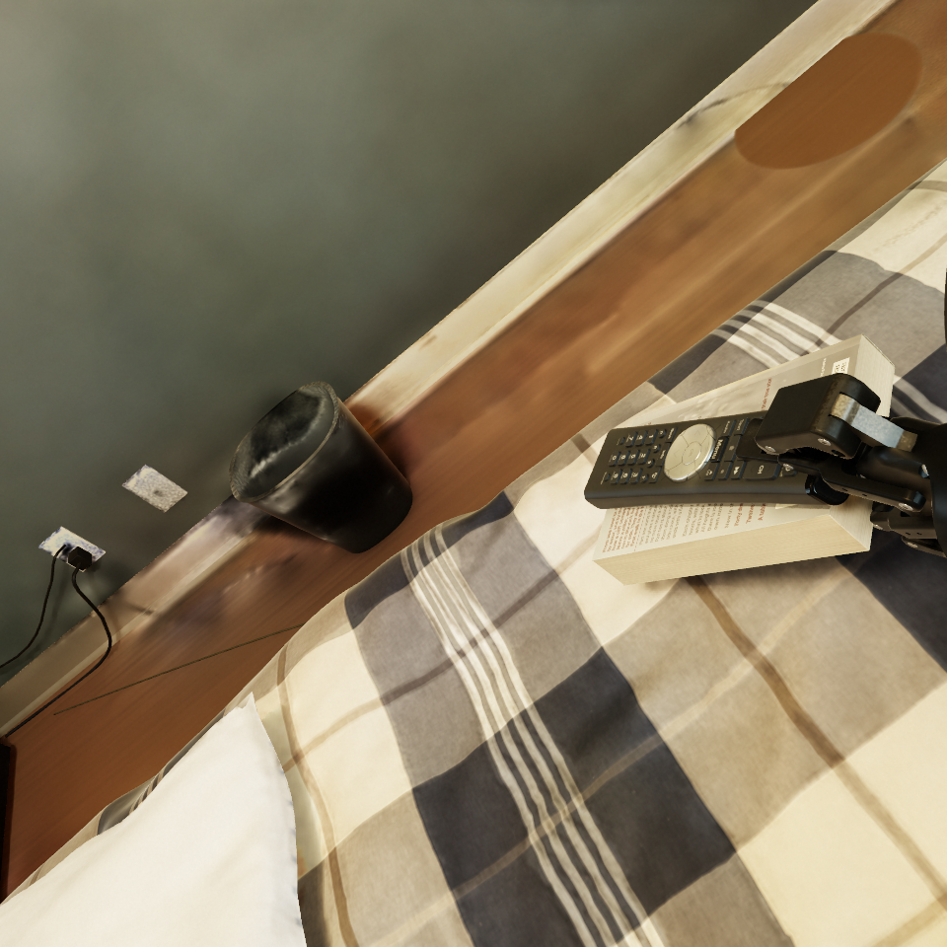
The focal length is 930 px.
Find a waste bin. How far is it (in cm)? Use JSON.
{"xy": [309, 464], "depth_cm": 160.8}
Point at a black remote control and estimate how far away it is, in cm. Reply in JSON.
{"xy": [635, 475], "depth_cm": 53.2}
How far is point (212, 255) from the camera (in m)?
1.694
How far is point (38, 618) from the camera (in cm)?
207.8
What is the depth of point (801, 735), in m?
0.499
